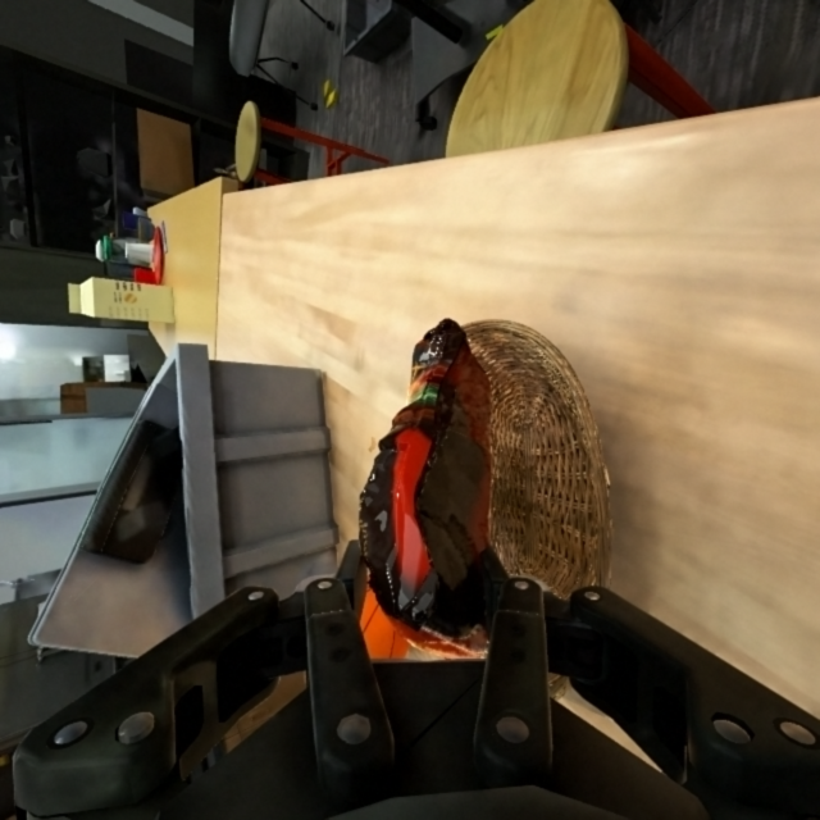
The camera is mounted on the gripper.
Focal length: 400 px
(1) L/R offset to the oval brown basket at (510,350) from the tips? Round it.
Solution: right by 6 cm
(2) Estimate the camera's range to the oval brown basket at (510,350). Round it.
Solution: 25 cm
(3) Hand frame: the oval brown basket at (510,350)'s up/down offset from the tool axis? Round it.
Solution: up by 9 cm
